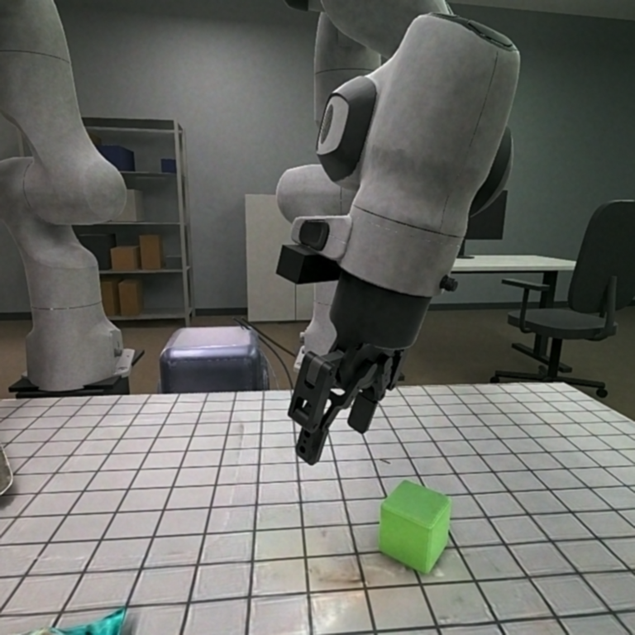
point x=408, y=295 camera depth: 12 inches
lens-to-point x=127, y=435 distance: 24 inches
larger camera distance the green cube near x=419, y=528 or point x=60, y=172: point x=60, y=172
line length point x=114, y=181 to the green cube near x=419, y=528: 26 inches
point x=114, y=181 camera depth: 27 inches
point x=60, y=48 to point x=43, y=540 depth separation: 10 inches
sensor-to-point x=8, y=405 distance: 27 inches
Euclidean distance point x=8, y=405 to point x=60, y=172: 15 inches
